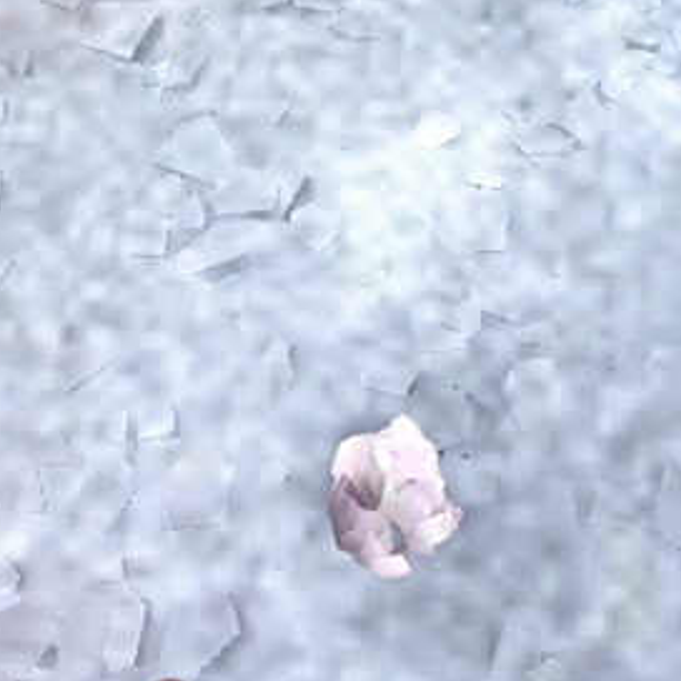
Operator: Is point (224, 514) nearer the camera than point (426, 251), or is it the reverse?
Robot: point (224, 514)
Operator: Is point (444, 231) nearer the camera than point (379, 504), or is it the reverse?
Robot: point (379, 504)
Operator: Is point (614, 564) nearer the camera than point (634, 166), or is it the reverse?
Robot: point (614, 564)
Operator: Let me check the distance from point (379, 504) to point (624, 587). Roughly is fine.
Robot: 2 inches
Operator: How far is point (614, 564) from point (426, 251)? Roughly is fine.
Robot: 3 inches
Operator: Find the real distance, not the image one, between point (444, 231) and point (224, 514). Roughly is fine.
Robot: 3 inches
